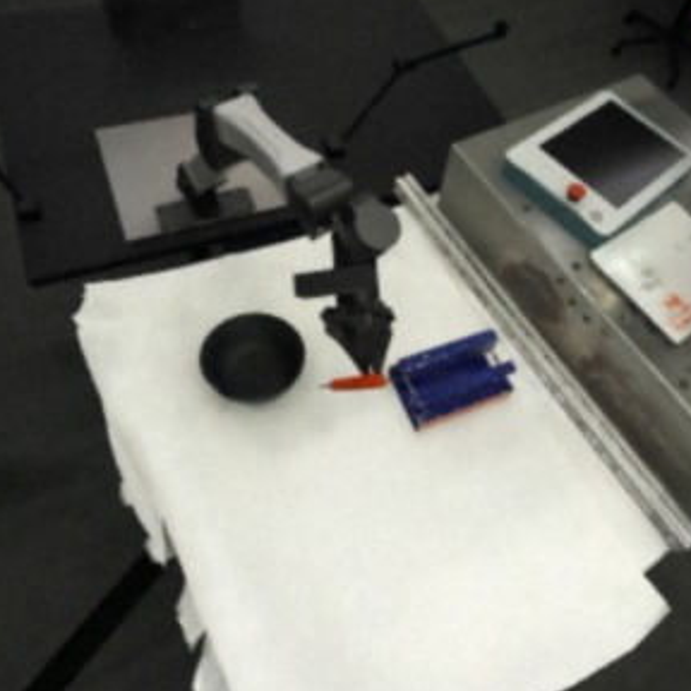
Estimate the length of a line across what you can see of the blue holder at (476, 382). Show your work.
Physical size ≈ 12.3 cm
Edges: (442, 345), (467, 412)
Size in the image = √((467 − 442)² + (412 − 345)²) = 72 px
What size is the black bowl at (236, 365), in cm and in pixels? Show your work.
Physical size ≈ 17.1 cm
Edges: (199, 358), (304, 358)
Size in the image = 304 − 199 = 105 px
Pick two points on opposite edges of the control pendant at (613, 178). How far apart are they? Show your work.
Physical size ≈ 24.1 cm
Edges: (549, 124), (650, 208)
Size in the image = √((650 − 549)² + (208 − 124)²) = 131 px
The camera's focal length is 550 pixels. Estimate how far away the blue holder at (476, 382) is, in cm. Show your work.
Depth = focal length × physical size / size in the image = 550 × 12.3 / 72 = 94.0 cm
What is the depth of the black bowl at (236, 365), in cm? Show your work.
Depth = focal length × physical size / size in the image = 550 × 17.1 / 105 = 89.6 cm
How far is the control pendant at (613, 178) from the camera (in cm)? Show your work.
Depth = focal length × physical size / size in the image = 550 × 24.1 / 131 = 101.2 cm
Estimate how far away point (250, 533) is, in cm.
83.3
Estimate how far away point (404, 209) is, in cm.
120.1
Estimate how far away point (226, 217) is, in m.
1.180
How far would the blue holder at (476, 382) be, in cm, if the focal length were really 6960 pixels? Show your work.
Depth = focal length × physical size / size in the image = 6960 × 12.3 / 72 = 1189.0 cm
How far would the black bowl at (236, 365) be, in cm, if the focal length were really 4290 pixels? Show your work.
Depth = focal length × physical size / size in the image = 4290 × 17.1 / 105 = 698.7 cm
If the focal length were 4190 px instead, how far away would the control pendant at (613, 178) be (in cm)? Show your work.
Depth = focal length × physical size / size in the image = 4190 × 24.1 / 131 = 770.8 cm
